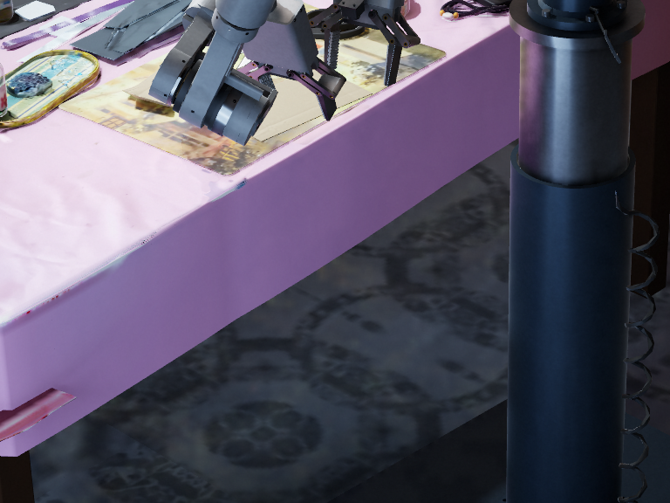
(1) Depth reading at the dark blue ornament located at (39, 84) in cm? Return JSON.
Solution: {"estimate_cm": 346}
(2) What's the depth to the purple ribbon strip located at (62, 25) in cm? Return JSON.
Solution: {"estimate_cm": 366}
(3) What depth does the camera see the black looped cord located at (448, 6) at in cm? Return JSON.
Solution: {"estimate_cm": 368}
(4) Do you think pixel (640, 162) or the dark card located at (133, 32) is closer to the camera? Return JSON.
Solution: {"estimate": "dark card located at (133, 32)"}
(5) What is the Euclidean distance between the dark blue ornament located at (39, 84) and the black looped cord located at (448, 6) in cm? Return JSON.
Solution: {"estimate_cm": 64}
